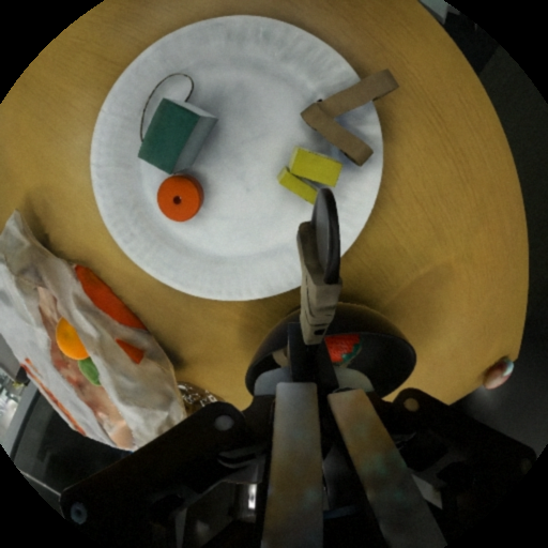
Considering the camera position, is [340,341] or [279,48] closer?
[279,48]

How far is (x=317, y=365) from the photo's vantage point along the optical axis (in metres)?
0.069

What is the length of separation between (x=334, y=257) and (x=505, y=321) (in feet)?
1.588

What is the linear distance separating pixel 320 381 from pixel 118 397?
216mm

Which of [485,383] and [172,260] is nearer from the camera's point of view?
[172,260]

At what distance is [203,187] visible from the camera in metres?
0.152

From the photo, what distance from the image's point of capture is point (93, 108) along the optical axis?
106mm

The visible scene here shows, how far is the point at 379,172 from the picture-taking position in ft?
0.414

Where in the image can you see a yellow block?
(324, 167)

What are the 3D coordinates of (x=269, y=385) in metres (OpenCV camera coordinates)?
(-0.002, 0.035, 0.064)

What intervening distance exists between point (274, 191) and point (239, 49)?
0.107 metres

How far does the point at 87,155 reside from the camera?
13.1 cm

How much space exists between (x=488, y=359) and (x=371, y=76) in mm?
604

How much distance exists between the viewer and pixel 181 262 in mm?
182

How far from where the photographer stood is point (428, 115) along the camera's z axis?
109 mm

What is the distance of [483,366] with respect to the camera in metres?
0.342

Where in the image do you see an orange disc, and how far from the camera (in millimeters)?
[184,194], 144 millimeters

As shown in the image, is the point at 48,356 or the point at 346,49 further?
the point at 48,356

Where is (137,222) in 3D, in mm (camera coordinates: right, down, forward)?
(-116, -44, 161)

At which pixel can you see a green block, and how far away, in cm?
(166, 143), 10.1 cm
